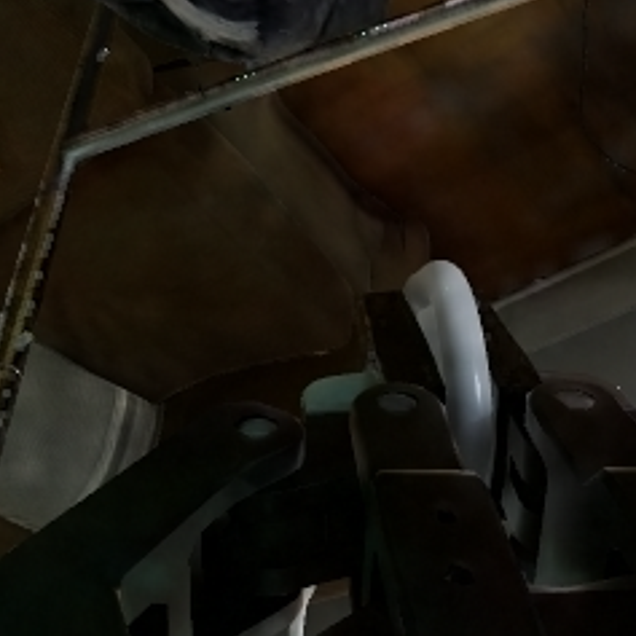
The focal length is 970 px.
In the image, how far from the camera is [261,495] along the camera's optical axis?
0.379 feet

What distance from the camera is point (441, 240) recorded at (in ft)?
6.750

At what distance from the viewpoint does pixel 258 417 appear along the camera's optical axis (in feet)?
0.399

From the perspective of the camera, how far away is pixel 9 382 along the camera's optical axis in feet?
2.009

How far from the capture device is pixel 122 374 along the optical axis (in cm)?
166.2

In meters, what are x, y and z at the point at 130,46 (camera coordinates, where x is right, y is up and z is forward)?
(-0.254, 0.367, 1.273)

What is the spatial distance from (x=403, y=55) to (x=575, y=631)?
1.707m

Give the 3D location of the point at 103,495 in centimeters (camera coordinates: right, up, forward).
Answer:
(-2.3, -1.9, 10.5)

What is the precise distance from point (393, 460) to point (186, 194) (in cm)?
126.8

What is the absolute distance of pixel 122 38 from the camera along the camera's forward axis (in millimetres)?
1261

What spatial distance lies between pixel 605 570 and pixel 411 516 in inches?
0.92

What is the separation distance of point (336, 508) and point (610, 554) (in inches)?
1.25

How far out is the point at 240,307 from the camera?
4.981 feet

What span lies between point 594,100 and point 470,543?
1822 millimetres

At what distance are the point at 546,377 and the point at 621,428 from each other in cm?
2.5

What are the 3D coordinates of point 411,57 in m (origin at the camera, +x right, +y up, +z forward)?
(0.165, 0.464, 1.726)

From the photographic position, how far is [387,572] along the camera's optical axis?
9.2cm

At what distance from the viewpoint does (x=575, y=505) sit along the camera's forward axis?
0.369 ft
